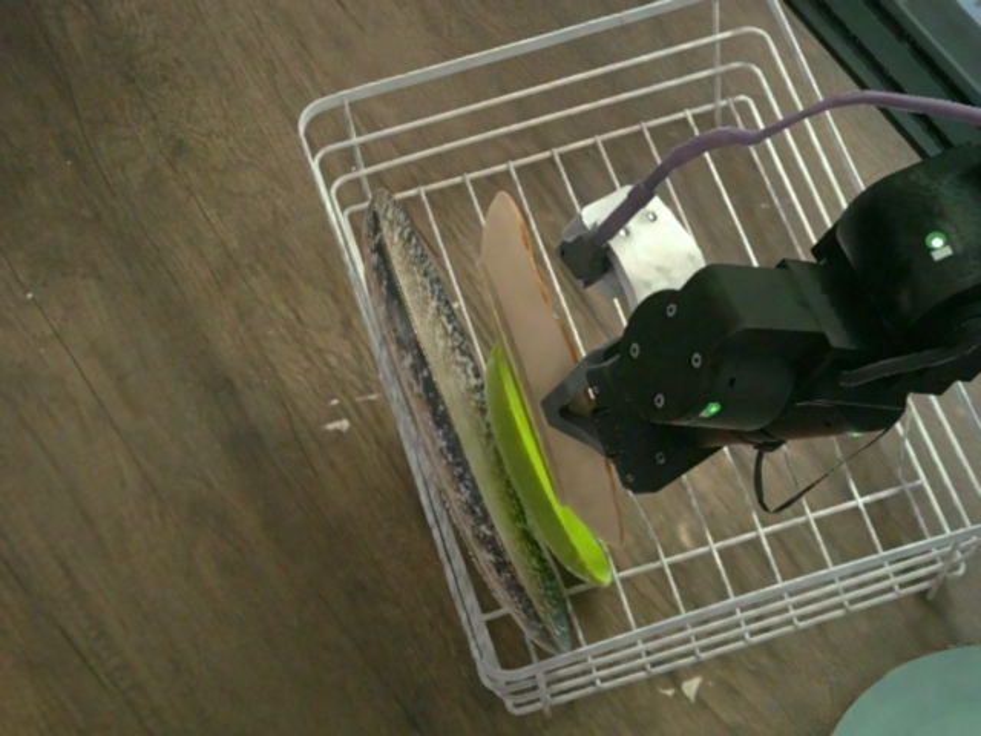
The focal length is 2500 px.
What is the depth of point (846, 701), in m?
1.42
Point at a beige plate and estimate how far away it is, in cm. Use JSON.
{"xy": [572, 476], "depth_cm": 126.9}
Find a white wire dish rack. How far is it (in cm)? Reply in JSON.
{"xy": [505, 51], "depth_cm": 153.3}
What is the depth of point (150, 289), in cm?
159.9
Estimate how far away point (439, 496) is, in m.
1.48
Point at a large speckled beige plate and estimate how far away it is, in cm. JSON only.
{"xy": [420, 367], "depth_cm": 123.0}
